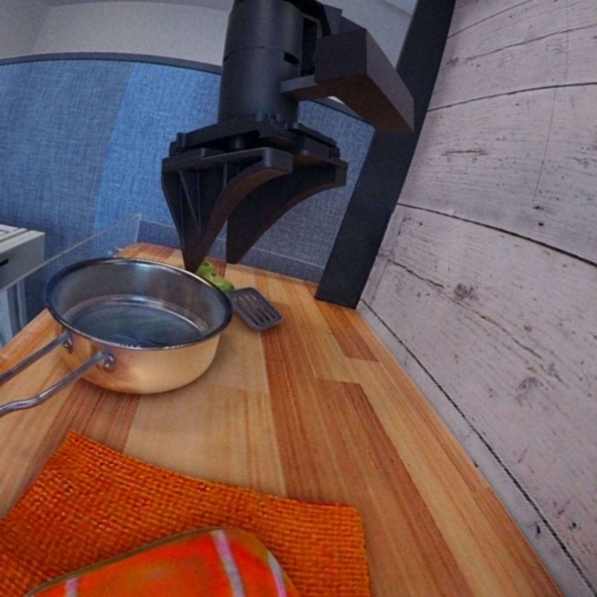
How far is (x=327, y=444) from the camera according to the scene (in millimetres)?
121

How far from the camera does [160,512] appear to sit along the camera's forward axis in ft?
0.205

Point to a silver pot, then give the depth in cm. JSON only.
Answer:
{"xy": [167, 329], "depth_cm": 16.4}

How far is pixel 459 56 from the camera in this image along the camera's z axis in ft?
0.625

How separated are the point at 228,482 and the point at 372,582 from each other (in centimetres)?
6.1

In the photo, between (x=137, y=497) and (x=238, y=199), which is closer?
(x=137, y=497)

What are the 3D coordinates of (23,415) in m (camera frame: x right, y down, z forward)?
(-0.104, 0.044, 0.071)

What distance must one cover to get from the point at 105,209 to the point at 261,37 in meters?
0.314

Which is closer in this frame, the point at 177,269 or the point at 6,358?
the point at 6,358

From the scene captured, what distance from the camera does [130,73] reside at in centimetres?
26.8

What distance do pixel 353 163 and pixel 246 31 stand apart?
0.262 metres

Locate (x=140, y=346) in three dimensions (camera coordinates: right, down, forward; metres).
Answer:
(-0.058, 0.017, 0.096)

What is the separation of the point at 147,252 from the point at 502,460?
1.105 ft

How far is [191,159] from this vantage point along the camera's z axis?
0.158m

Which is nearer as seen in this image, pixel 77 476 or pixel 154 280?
pixel 77 476

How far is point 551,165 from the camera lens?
111 mm

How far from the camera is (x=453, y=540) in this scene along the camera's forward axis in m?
0.079

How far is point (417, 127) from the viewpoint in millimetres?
247
